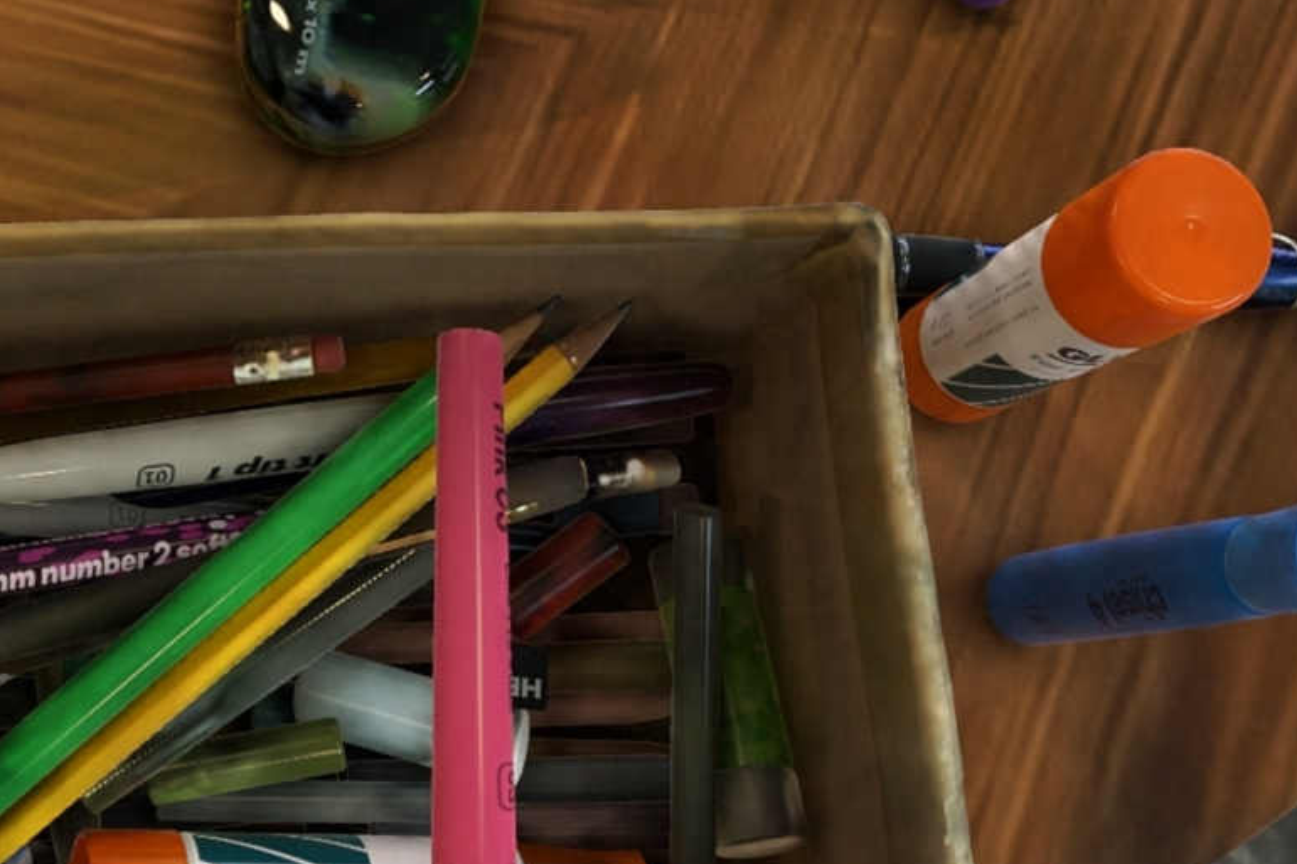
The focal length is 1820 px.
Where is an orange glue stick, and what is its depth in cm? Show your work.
Position in the image: (960, 334)
Opposite edges: (965, 273), (1033, 393)
Size in the image = sqrt((1033 - 965)^2 + (393 - 273)^2) = 138 px
Actual size: about 2.6 cm
Depth = focal length * actual size / size in the image = 1820 * 2.6 / 138 = 34.3 cm
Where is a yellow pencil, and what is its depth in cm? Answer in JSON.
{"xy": [376, 528], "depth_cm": 29.8}
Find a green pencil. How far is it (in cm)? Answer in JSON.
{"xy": [74, 723], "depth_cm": 29.2}
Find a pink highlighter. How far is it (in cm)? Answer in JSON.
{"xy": [477, 689], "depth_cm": 20.6}
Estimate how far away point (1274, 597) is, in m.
0.271
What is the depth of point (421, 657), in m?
0.351
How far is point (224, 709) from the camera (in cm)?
30.6
